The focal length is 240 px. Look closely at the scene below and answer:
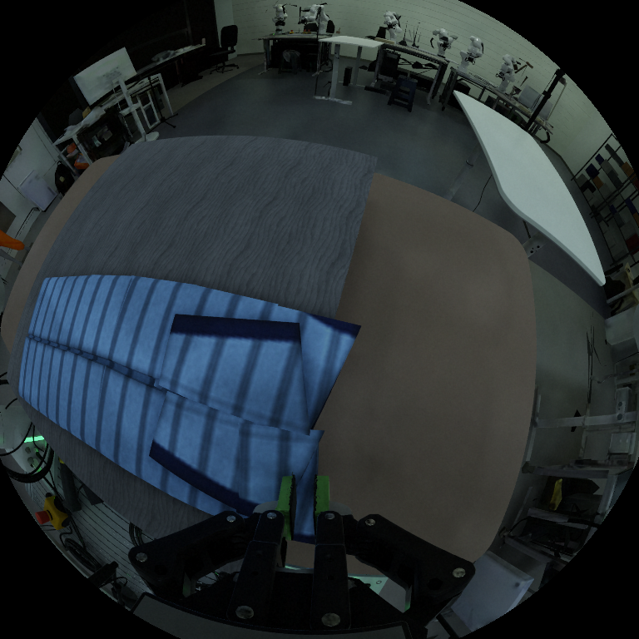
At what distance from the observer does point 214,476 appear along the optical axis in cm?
12.7

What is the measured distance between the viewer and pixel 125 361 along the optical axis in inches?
5.88

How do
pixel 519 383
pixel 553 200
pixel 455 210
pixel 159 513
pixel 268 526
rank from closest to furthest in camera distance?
pixel 268 526 < pixel 159 513 < pixel 519 383 < pixel 455 210 < pixel 553 200

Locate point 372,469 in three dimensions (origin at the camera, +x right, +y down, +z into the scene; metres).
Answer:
(0.058, 0.166, 0.225)

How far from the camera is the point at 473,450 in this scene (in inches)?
9.14

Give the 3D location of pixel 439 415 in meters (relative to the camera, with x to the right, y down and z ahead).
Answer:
(0.144, 0.115, 0.246)

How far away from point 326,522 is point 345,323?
128 mm

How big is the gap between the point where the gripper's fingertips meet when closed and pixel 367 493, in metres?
0.137

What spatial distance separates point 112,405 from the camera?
13.7 cm

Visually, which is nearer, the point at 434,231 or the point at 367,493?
the point at 367,493

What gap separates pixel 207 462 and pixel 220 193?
0.248m

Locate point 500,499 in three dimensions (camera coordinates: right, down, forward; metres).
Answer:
(0.263, 0.262, 0.206)

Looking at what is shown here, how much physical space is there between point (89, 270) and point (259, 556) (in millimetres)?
309

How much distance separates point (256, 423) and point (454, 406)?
0.237 m

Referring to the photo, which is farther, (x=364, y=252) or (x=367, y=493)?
(x=364, y=252)

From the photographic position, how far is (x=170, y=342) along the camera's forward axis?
0.153 meters

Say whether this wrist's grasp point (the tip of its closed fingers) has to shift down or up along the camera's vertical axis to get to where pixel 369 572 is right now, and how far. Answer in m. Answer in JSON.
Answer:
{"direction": "down", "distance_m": 0.210}

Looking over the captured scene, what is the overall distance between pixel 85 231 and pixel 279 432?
355mm

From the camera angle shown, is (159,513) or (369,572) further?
(369,572)

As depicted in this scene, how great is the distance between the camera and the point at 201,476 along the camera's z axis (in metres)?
0.126

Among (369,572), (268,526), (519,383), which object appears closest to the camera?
(268,526)

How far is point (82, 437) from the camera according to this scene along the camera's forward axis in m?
0.123

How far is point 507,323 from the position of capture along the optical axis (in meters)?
0.290

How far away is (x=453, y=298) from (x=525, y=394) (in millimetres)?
196

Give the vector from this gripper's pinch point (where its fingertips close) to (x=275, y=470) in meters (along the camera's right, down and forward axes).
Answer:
(-0.019, -0.010, 0.004)

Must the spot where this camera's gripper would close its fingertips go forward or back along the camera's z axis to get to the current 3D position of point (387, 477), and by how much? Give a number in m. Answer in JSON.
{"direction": "forward", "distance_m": 0.094}

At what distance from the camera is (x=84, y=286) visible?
16.7 cm
